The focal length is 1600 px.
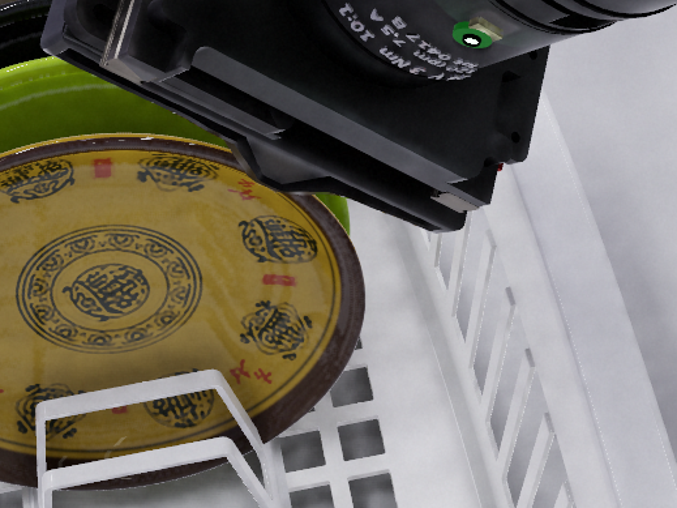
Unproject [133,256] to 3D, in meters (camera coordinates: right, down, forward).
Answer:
(-0.061, 0.001, 0.477)

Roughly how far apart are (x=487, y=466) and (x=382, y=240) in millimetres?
98

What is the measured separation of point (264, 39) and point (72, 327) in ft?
0.717

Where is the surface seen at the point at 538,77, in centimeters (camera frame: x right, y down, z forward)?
(4.3, -3.8, 34.4)

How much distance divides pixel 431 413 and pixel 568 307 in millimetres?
143

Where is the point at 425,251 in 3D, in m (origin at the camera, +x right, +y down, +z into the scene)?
(0.030, -0.001, 0.549)

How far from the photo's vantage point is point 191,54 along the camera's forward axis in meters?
0.286

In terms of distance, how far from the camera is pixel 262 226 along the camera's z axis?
0.476 metres

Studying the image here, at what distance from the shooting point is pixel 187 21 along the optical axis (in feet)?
0.941

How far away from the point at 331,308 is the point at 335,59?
0.197m

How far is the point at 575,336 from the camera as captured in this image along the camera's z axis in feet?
1.307

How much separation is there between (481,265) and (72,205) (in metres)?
0.121

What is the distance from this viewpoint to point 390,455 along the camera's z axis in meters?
0.531

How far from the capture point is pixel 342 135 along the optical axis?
31.4 cm

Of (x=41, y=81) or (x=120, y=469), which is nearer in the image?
(x=41, y=81)

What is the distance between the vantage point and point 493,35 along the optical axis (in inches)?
10.84

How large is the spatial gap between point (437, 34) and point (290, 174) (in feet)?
0.413

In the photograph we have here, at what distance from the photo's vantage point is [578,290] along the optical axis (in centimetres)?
40.5

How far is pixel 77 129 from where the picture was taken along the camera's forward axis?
47.4cm
